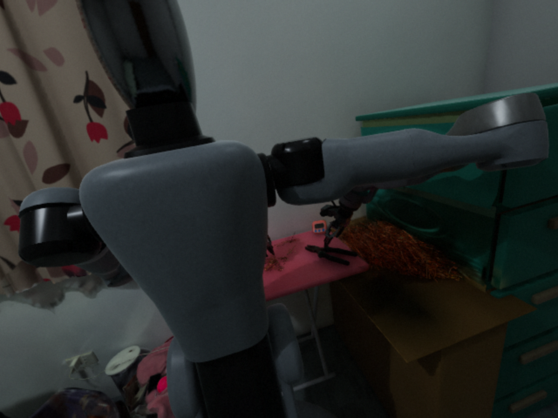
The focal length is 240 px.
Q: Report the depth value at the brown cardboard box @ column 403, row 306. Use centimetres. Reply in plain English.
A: I'd say 68.0 centimetres.
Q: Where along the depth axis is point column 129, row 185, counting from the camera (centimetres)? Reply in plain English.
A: Depth: 30.9 centimetres.
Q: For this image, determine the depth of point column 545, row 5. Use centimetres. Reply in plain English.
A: About 90.6 centimetres from the camera.
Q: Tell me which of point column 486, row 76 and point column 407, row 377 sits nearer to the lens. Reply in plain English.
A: Going with point column 407, row 377.
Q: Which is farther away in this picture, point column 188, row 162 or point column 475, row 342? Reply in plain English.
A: Point column 475, row 342 is further away.
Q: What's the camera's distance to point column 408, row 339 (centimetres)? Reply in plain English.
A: About 58.4 centimetres from the camera.
